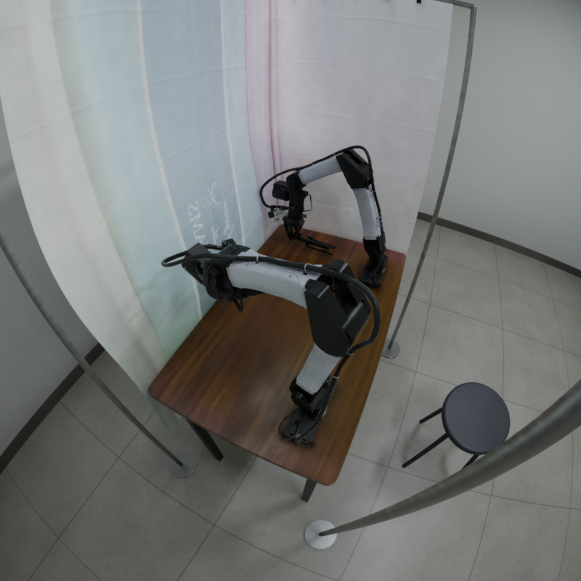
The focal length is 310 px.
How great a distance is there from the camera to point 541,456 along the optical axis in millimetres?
1194

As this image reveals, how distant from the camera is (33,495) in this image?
1.01m

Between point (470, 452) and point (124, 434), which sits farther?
point (124, 434)

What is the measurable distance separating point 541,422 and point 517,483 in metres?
1.75

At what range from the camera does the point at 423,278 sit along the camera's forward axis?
2.27m

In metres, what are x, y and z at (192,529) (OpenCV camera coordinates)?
(-0.427, 1.067, 1.062)

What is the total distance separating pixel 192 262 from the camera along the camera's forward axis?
0.64m

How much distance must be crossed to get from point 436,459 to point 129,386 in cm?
171.2

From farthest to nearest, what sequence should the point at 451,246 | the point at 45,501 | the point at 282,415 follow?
the point at 451,246 → the point at 45,501 → the point at 282,415

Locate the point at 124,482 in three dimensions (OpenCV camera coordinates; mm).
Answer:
(-809, 948, 1184)

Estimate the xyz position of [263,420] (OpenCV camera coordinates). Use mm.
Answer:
(-67, 336, 757)

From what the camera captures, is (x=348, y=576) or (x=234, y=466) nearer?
(x=348, y=576)

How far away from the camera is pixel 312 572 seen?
36.97 inches

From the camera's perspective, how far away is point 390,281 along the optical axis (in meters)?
1.14

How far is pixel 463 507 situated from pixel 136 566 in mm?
1537

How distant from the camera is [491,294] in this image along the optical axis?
7.030ft

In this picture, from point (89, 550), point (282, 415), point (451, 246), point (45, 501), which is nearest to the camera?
point (282, 415)

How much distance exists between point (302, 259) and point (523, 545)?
1817 millimetres

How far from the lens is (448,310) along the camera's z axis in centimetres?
202.8

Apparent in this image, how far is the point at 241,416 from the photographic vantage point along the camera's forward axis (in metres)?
0.76

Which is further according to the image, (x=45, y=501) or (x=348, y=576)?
(x=45, y=501)

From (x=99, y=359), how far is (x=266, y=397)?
1.46 m

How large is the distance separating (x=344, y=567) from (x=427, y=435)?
2.559ft
